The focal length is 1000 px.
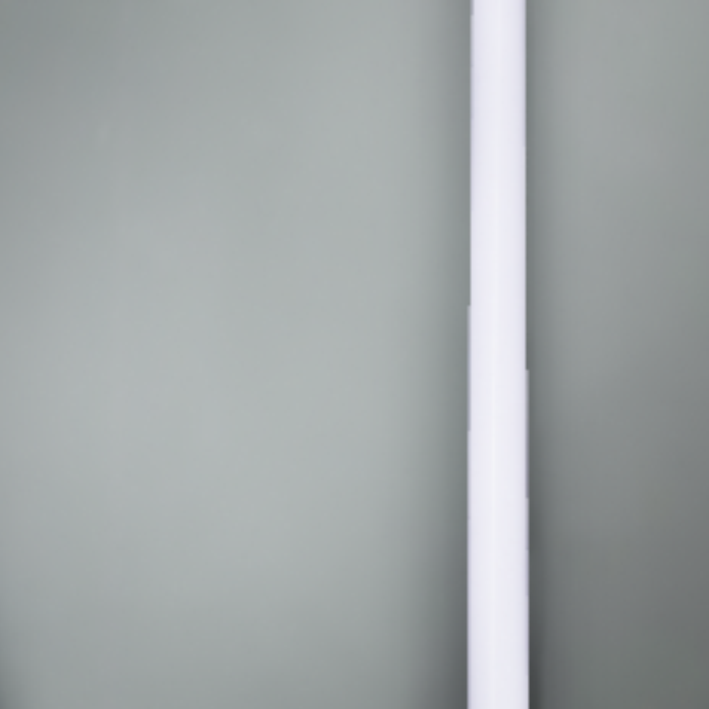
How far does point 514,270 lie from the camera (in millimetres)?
122

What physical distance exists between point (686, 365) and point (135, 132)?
0.257 feet

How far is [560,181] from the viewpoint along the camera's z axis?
13.1cm

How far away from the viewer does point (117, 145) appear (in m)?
0.14

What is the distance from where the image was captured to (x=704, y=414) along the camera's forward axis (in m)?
0.12

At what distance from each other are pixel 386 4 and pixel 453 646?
86 millimetres

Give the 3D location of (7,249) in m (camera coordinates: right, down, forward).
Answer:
(-0.044, -0.013, 0.138)

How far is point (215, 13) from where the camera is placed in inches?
5.63

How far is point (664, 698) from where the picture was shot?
112 millimetres

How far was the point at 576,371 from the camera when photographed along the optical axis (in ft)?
0.41

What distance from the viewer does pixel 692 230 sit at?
0.415 ft

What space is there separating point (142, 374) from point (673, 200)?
0.236 ft

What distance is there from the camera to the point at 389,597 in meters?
0.12

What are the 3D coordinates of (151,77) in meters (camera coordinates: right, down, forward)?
(-0.026, -0.036, 0.142)

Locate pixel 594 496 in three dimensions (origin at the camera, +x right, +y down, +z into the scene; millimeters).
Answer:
(30, 18, 120)
